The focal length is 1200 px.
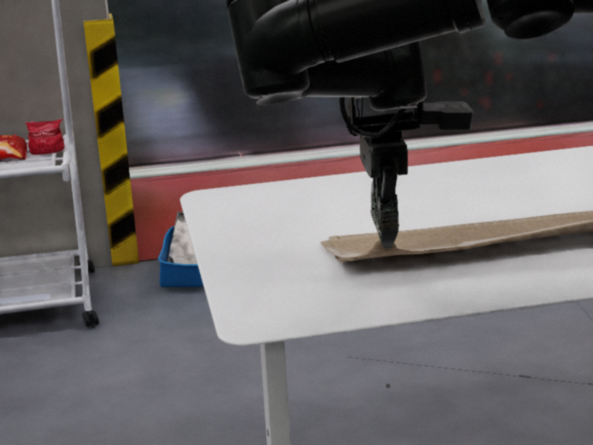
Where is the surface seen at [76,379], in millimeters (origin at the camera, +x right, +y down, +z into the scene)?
(-581, 415, 3174)

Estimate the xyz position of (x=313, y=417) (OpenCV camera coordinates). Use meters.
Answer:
(0.042, 0.477, 2.935)

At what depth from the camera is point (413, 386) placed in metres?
3.05

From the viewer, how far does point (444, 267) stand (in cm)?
182.5

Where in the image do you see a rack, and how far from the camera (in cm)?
[49, 287], 353.3 cm

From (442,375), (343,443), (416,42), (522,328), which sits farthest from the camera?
(522,328)

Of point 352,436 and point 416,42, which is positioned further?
point 352,436

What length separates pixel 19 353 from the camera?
10.926ft

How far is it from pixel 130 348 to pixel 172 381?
0.23 m

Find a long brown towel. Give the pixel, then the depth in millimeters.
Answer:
(572,220), 1955 millimeters

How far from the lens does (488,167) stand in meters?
2.22

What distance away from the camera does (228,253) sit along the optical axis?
6.276 ft

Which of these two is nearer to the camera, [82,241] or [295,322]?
[295,322]

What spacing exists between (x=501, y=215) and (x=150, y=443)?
1227 millimetres

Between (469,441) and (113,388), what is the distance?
937mm

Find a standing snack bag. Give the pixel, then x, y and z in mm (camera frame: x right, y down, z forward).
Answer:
(38,139), at (-743, -239, 3464)

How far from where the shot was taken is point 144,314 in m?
3.52

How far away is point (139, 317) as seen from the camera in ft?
11.48

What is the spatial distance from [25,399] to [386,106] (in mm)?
1839

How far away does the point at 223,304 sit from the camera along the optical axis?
5.731ft
